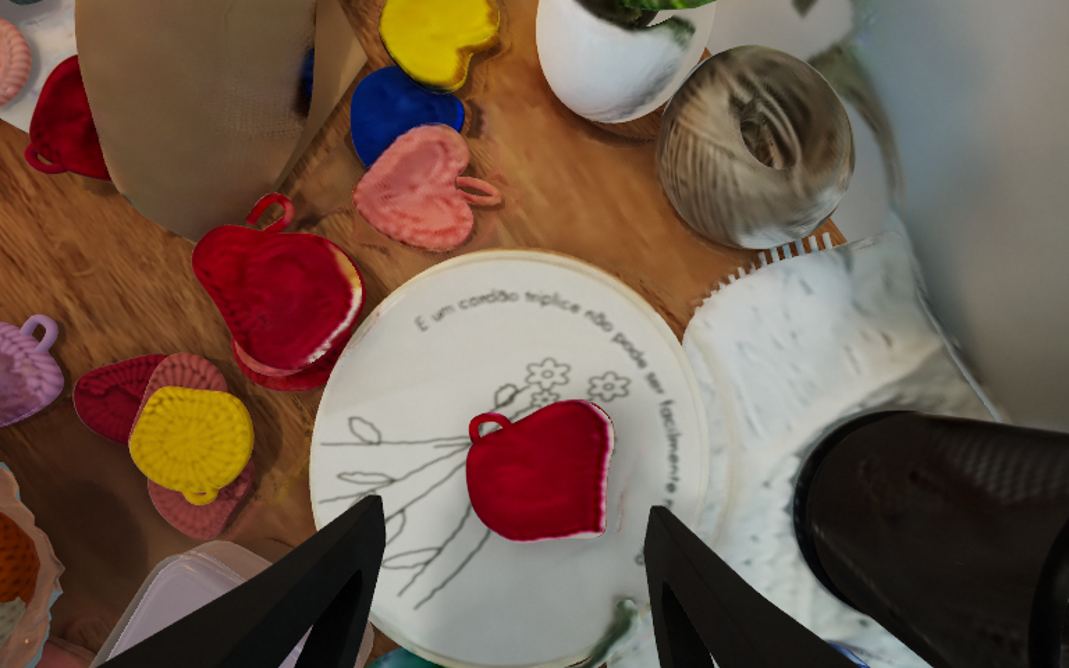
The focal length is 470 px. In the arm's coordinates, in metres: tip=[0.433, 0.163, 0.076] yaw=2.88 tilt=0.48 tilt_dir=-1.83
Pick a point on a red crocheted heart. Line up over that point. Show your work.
Red crocheted heart: pixel (511, 473)
Spot straight below the gripper: (521, 461)
Gap right in the picture ≈ -0.004 m
Gap up in the picture ≈ -0.005 m
Picture right, in the arm's axes = (cos(yaw), sin(yaw)) = (cos(2.88), sin(2.88)) = (-0.966, 0.259)
Picture up, in the arm's axes = (-sin(yaw), cos(yaw)) = (-0.259, -0.966)
Move = gap right · picture right + gap up · picture up = -0.004 · (-0.966, 0.259) + (-0.005) · (-0.259, -0.966) = (0.005, 0.004) m
Goal = tip + move = (0.433, 0.163) + (0.005, 0.004) = (0.438, 0.167) m
Length of the move = √(0.005² + 0.004²) = 0.006 m
Lined up already (within 0.02 m)? 0.006 < 0.02, so yes
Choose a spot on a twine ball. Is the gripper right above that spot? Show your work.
Twine ball: pixel (748, 173)
Spot straight below the gripper: (521, 461)
Gap right in the picture ≈ 0.072 m
Gap up in the picture ≈ 0.102 m
Picture right, in the arm's axes = (cos(yaw), sin(yaw)) = (cos(2.88), sin(2.88)) = (-0.966, 0.259)
Picture up, in the arm's axes = (-sin(yaw), cos(yaw)) = (-0.259, -0.966)
Move = gap right · picture right + gap up · picture up = 0.072 · (-0.966, 0.259) + 0.102 · (-0.259, -0.966) = (-0.096, -0.080) m
Goal = tip + move = (0.433, 0.163) + (-0.096, -0.080) = (0.337, 0.083) m
Length of the move = √((-0.096)² + (-0.080)²) = 0.125 m
Lined up (within 0.02 m)? 0.125 ≥ 0.02, so no
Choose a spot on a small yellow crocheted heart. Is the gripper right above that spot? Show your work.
Small yellow crocheted heart: pixel (212, 447)
Spot straight below the gripper: (521, 461)
Gap right in the picture ≈ -0.115 m
Gap up in the picture ≈ 0.000 m
Picture right, in the arm's axes = (cos(yaw), sin(yaw)) = (cos(2.88), sin(2.88)) = (-0.966, 0.259)
Picture up, in the arm's axes = (-sin(yaw), cos(yaw)) = (-0.259, -0.966)
Move = gap right · picture right + gap up · picture up = -0.115 · (-0.966, 0.259) + 0.000 · (-0.259, -0.966) = (0.111, -0.030) m
Goal = tip + move = (0.433, 0.163) + (0.111, -0.030) = (0.544, 0.133) m
Length of the move = √(0.111² + (-0.030)²) = 0.115 m
Lined up (within 0.02 m)? 0.115 ≥ 0.02, so no
